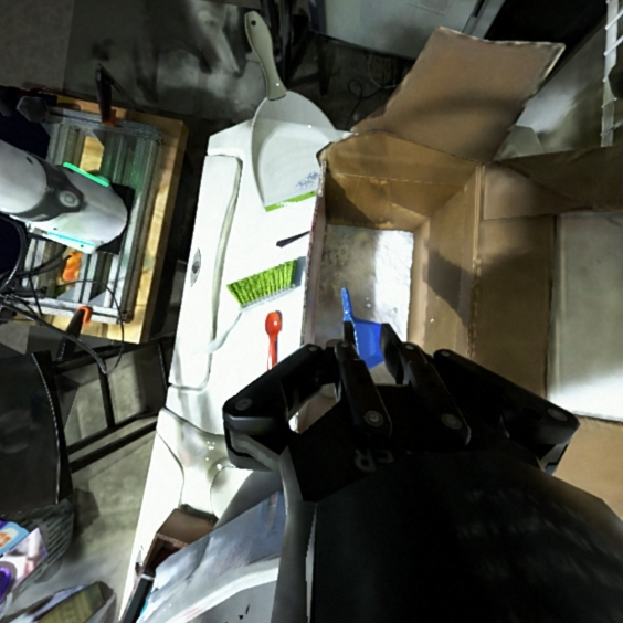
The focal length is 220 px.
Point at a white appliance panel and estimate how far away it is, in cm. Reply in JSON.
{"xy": [202, 282], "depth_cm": 49.2}
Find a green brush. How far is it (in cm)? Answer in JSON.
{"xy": [274, 288], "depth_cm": 43.2}
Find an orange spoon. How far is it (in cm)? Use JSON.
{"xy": [270, 329], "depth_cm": 45.8}
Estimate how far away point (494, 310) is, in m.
0.188
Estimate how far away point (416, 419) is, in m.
0.081
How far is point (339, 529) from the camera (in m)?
0.038
